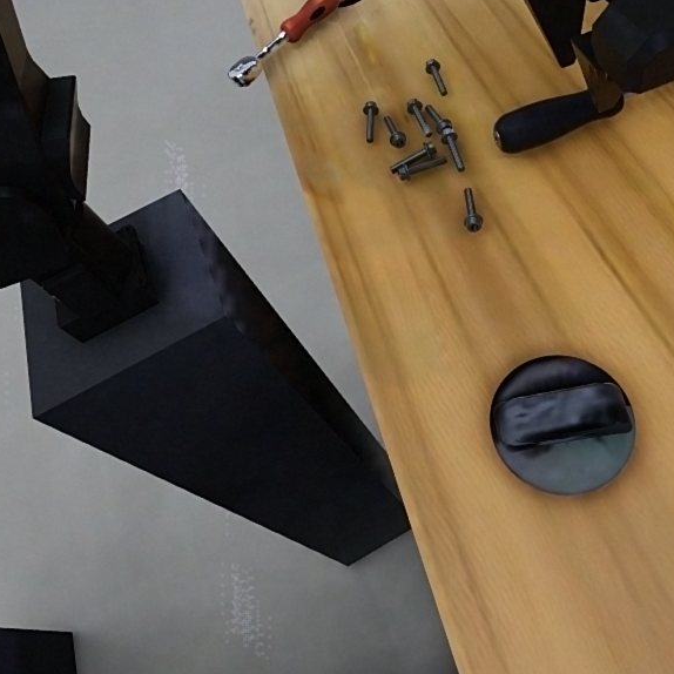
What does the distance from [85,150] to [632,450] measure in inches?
13.44

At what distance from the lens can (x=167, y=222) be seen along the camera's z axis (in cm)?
47.2

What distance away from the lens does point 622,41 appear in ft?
0.822

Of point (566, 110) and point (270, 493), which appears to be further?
point (270, 493)

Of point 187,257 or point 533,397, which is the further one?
point 187,257

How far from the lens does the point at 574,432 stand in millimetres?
287

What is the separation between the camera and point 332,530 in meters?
0.869

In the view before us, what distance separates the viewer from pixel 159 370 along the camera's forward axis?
433mm

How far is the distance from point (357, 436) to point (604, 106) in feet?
1.806

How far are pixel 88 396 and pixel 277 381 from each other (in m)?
0.142

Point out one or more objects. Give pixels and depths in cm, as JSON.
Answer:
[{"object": "red handled ratchet wrench", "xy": [254, 63], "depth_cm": 50.7}, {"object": "black round cap", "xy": [585, 410], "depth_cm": 28.8}]

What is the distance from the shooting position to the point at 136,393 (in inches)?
17.49

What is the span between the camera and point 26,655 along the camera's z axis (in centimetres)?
103.9

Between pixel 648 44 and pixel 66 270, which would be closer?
pixel 648 44

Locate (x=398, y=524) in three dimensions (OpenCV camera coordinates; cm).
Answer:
(10.5, 29.4, 99.0)

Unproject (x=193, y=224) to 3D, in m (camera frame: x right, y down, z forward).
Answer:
(-0.109, -0.089, 0.463)

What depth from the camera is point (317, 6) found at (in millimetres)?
521

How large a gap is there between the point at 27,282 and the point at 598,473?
1.413 ft
